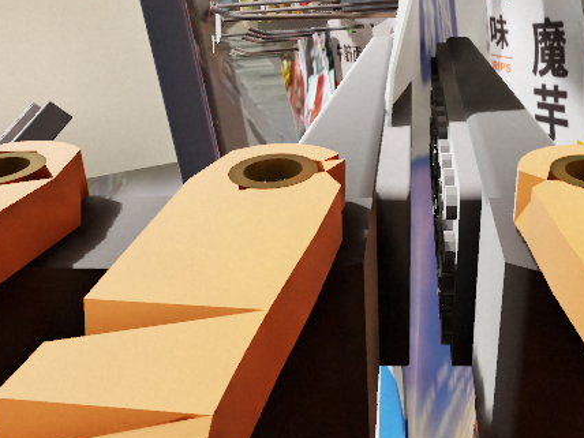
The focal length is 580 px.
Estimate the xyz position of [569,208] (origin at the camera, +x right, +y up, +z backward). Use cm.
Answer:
(1.6, 0.1, -3.2)

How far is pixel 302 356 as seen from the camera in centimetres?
4.1

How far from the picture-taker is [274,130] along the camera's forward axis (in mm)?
1669

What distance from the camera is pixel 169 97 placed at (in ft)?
1.412

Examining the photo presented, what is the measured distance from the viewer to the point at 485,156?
0.170ft

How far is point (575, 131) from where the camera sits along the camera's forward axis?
29.2 centimetres

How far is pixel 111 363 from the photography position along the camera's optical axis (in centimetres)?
2.5

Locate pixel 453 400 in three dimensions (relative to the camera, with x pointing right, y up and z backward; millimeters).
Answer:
(38, -42, -134)

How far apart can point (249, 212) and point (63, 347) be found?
1.3 centimetres

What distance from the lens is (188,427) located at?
0.022 metres

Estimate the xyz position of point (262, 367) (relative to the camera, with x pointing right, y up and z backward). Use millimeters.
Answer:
(-1, -6, -27)

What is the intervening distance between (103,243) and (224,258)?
0.050 ft

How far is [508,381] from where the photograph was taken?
0.131ft

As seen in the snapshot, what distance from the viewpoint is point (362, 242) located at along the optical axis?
0.040m
